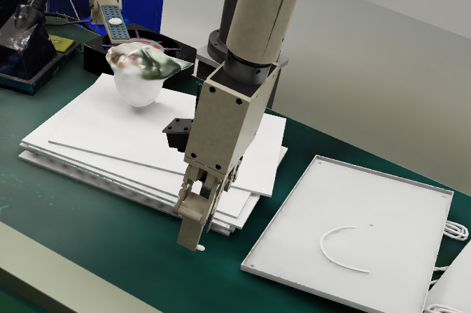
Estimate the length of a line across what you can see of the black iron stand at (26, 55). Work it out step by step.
Physical size ≈ 9.9 cm
Opposite edges: (1, 87), (46, 31)
Size in the image = sqrt((46 - 1)^2 + (87 - 31)^2) = 72 px
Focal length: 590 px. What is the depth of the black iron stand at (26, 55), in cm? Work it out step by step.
Distance = focal length * physical size / size in the image = 590 * 9.9 / 72 = 81.1 cm
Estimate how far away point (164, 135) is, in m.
0.715
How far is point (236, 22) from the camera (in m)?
0.450
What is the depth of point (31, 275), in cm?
54.3
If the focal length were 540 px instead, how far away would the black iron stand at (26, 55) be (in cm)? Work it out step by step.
Distance = focal length * physical size / size in the image = 540 * 9.9 / 72 = 74.2 cm
